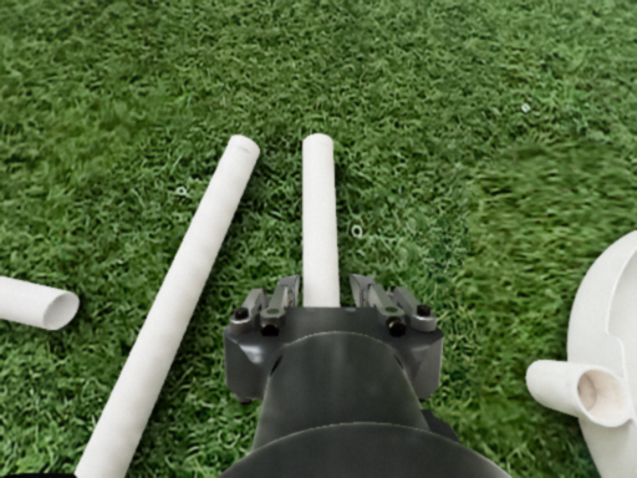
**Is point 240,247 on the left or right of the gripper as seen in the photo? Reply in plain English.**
Relative to my fingers, point 240,247 is on my left.

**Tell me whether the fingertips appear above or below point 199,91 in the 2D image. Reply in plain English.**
In the 2D image, the fingertips are below point 199,91.

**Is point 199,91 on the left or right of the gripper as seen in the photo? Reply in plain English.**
Relative to my fingers, point 199,91 is on my left.

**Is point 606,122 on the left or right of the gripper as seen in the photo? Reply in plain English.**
Relative to my fingers, point 606,122 is on my right.

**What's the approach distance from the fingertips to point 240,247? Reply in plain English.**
Along the tool axis, point 240,247 sits beyond the tool tip by 1 inch.

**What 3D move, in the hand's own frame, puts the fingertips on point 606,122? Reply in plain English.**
The fingertips will meet point 606,122 after a gripper-frame move of 12 inches right, 6 inches up and 4 inches forward.

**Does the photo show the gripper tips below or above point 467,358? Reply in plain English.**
The gripper tips appear above point 467,358 in the photo.

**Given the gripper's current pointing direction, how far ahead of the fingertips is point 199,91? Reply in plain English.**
The approach depth from the fingertips to point 199,91 is about 4 inches.

